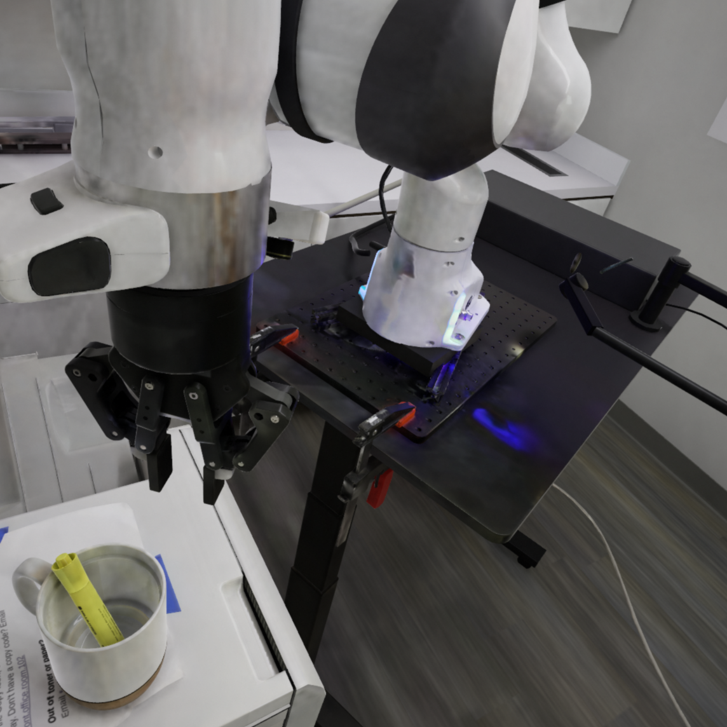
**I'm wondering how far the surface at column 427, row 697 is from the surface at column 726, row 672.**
~926mm

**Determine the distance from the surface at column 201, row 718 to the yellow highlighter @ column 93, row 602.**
~138mm

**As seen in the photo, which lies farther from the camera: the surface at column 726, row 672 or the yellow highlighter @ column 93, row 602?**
the surface at column 726, row 672

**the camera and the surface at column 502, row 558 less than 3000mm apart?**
yes

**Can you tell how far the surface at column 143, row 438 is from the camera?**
~366mm

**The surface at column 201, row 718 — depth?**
~487mm

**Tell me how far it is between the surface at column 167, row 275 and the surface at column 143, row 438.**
~144mm

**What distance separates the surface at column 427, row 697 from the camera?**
~1503mm

